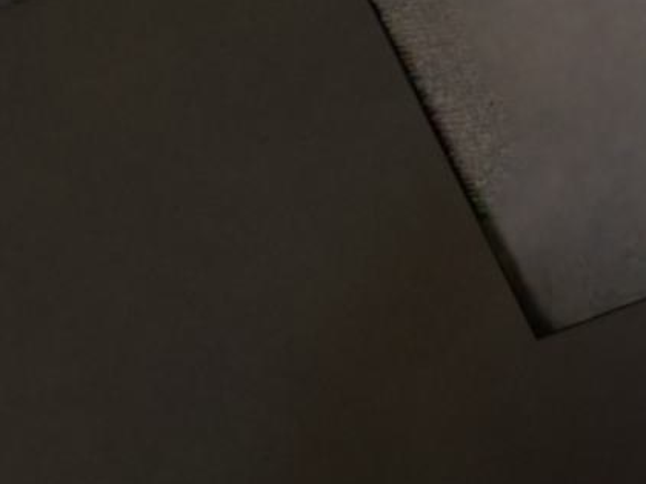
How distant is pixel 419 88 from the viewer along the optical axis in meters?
0.160

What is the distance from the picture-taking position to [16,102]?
0.155m

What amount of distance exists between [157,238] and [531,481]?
2.61 inches

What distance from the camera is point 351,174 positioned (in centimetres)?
15.2

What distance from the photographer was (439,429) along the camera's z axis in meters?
0.134

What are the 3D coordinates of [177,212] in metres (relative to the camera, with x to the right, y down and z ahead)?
(-0.023, -0.004, 0.148)

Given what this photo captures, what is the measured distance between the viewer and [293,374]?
137mm

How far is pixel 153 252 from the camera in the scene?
14.5 cm

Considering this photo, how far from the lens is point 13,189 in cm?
14.8

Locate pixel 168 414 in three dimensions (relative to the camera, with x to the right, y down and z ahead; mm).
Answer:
(-22, 25, 133)

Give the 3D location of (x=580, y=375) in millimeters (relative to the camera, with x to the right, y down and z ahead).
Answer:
(38, 20, 139)

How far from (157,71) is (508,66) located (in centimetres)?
5.8

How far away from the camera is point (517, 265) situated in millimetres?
147

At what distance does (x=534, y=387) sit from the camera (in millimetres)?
138
